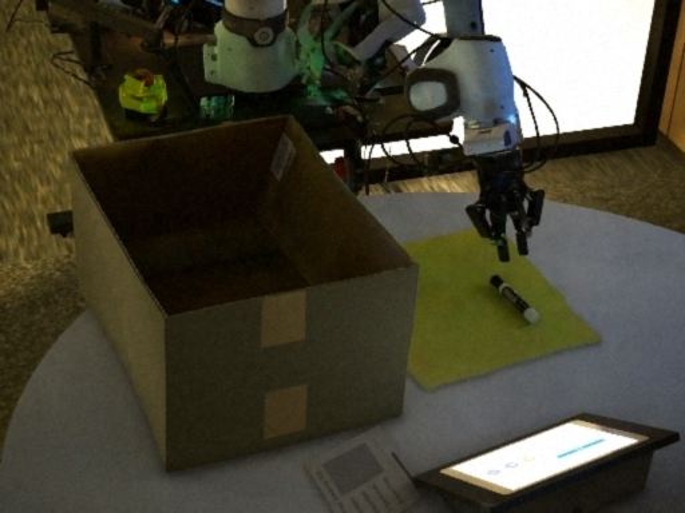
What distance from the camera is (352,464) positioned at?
1878mm

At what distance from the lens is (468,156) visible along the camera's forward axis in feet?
7.213

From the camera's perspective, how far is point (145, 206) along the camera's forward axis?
214.2cm

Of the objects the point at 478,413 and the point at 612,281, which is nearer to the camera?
the point at 478,413

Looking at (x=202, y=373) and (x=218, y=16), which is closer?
(x=202, y=373)

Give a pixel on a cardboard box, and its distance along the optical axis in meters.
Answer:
(260, 301), 1.756 meters

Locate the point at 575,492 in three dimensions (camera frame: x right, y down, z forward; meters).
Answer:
(0.301, 0.305, 1.773)

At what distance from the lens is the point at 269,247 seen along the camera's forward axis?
2.285 meters

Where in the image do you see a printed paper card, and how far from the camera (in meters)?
(353, 466), 1.874 meters

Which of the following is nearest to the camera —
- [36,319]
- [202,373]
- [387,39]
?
[202,373]

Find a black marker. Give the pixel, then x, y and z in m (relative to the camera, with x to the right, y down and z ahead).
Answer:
[527, 314], at (0.291, 0.091, 2.153)

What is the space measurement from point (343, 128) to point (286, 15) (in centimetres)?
22.9

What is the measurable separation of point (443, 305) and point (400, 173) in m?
1.744

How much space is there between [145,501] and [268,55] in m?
0.981

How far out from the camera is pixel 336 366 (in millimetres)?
1863

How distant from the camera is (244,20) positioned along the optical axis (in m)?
2.450

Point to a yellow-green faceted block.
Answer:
(135, 100)

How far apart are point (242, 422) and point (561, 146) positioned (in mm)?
2389

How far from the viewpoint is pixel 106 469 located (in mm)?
1855

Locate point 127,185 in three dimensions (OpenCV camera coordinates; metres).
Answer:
(-0.330, -0.110, 2.114)

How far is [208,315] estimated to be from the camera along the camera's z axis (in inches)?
68.31
